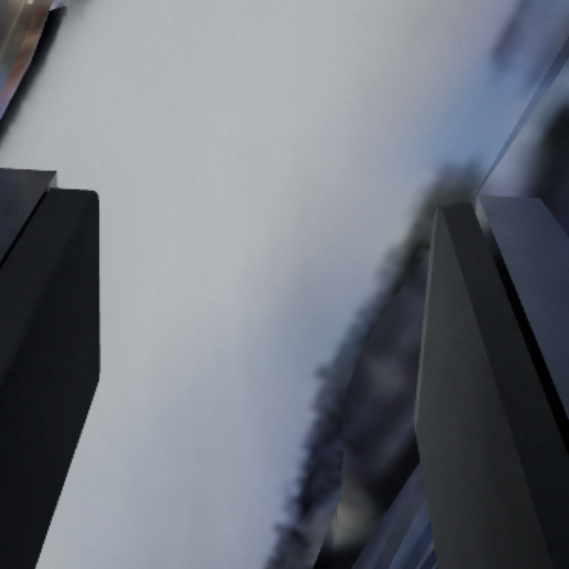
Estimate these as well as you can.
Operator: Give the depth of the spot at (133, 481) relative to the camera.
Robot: 5.7 inches
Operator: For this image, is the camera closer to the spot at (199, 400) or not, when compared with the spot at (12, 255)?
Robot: No
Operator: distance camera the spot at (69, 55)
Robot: 4.9 inches
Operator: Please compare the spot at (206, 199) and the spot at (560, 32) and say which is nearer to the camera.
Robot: The spot at (560, 32)
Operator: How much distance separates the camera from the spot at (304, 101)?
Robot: 4.3 inches
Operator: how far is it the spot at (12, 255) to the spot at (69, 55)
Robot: 2.6 inches
